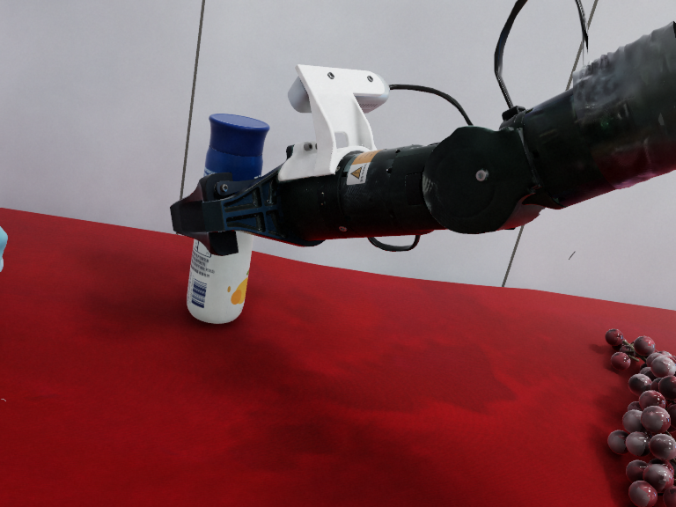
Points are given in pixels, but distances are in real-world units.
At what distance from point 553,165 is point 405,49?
1.267ft

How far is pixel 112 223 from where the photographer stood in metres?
0.680

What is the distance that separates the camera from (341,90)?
0.412m

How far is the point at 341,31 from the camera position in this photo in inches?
24.53

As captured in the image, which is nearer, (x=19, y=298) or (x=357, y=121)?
(x=357, y=121)

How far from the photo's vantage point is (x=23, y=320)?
461 millimetres

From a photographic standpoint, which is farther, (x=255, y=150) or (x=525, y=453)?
(x=255, y=150)

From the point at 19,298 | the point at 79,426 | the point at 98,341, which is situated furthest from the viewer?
the point at 19,298

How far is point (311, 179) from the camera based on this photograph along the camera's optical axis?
400mm

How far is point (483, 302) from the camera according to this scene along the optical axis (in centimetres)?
67.6

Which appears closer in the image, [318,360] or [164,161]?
[318,360]

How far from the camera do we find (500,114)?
26.46 inches

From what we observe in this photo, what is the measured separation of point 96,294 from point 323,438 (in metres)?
0.252

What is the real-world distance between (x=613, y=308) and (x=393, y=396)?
0.410 meters

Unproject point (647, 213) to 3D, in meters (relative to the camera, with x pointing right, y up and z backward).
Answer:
(0.383, 0.050, -0.734)

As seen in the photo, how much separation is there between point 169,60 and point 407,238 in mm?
334

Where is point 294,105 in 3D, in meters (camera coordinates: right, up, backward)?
(-0.031, 0.104, -0.418)

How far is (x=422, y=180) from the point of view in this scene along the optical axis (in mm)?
338

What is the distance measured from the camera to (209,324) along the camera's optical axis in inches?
20.14

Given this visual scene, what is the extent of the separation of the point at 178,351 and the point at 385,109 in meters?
0.354

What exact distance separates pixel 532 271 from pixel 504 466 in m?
0.384

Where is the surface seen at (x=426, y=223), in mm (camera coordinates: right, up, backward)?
(52, 18, -352)

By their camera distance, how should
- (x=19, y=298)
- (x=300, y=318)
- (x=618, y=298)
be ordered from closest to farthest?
(x=19, y=298) < (x=300, y=318) < (x=618, y=298)
